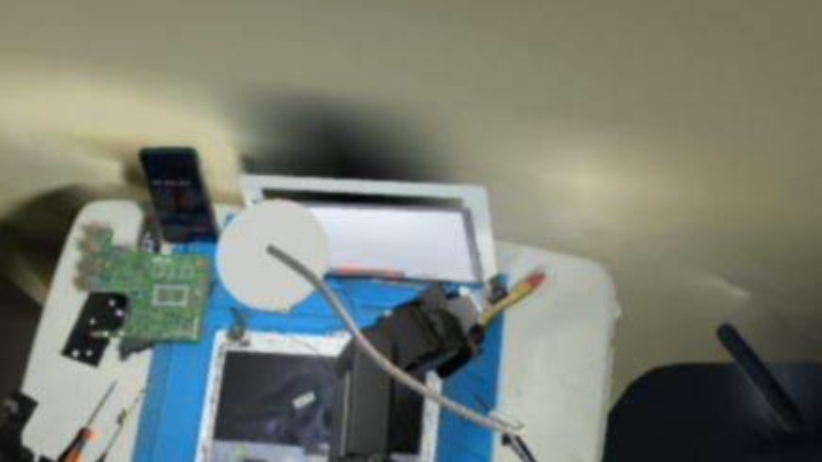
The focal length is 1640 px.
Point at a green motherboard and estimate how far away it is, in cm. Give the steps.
Pixel: (180, 298)
Edges: (86, 280), (212, 294)
Size in pixels = sqrt((212 - 86)^2 + (294 - 280)^2) = 127 px
Real size: about 17.2 cm
Distance = focal length * real size / size in pixels = 1640 * 17.2 / 127 = 222.1 cm
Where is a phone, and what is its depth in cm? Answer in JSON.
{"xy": [189, 219], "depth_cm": 214.8}
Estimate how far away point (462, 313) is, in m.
1.934
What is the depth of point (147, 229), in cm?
218.9
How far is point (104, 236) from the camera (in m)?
2.178
